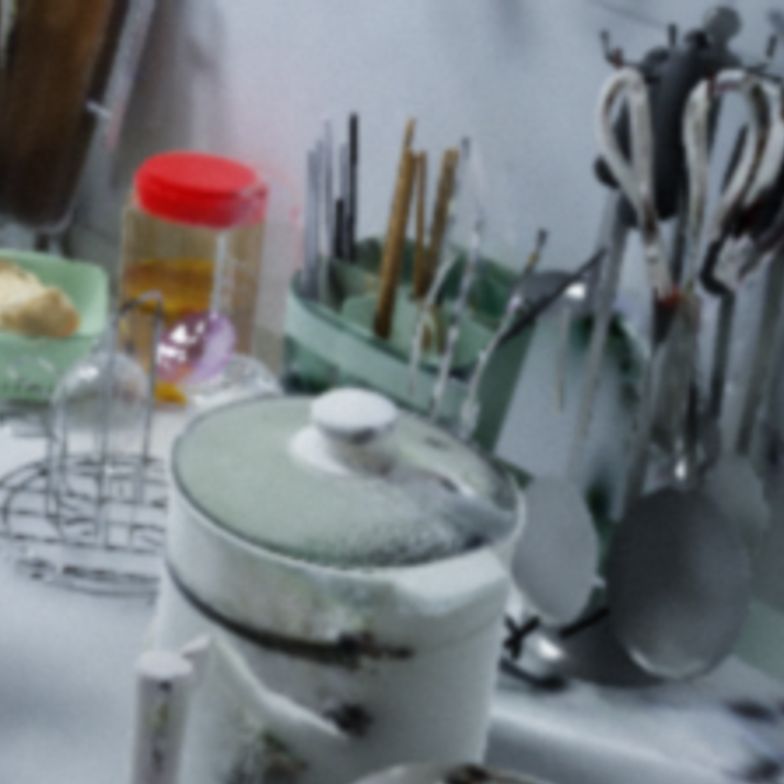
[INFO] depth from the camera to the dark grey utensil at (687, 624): 952 mm
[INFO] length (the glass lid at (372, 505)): 162 mm
